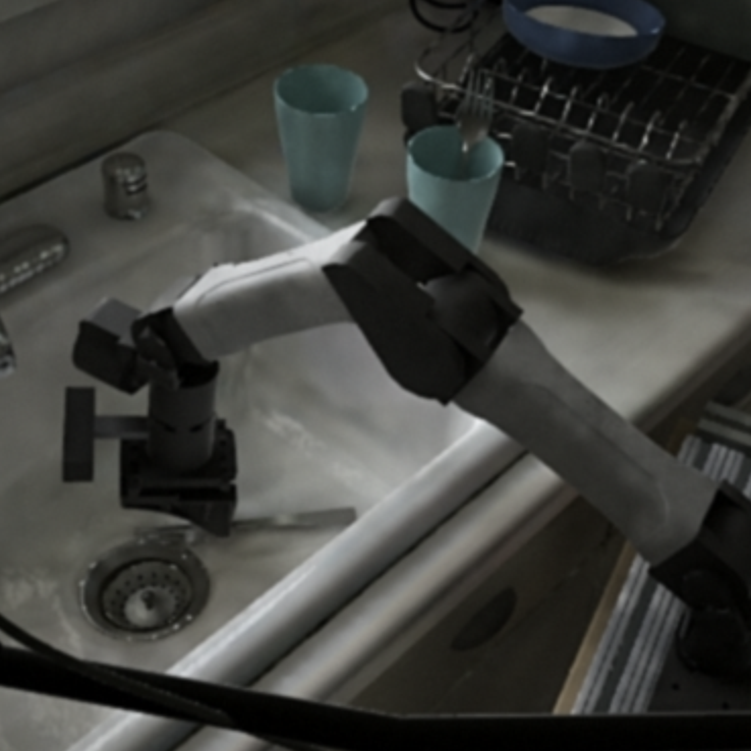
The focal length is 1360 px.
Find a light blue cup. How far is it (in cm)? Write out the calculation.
Location: (324, 180)
Opposite edges: (321, 65), (321, 213)
Apparent size = 213 - 65 = 148 px
True size ≈ 14.4 cm
Depth = focal length · true size / apparent size = 1360 · 14.4 / 148 = 132.3 cm
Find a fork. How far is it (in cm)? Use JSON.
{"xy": [326, 517], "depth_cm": 130.6}
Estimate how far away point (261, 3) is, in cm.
150.3
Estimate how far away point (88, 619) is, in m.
1.217
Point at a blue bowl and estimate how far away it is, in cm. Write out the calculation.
Location: (574, 53)
Opposite edges: (503, 8), (659, 40)
Apparent size = √((659 - 503)² + (40 - 8)²) = 159 px
True size ≈ 17.1 cm
Depth = focal length · true size / apparent size = 1360 · 17.1 / 159 = 146.3 cm
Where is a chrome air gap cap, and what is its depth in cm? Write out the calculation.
Location: (129, 171)
Opposite edges: (126, 151), (126, 219)
Apparent size = 219 - 151 = 68 px
True size ≈ 6.5 cm
Depth = focal length · true size / apparent size = 1360 · 6.5 / 68 = 130.0 cm
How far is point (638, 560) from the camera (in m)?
1.134
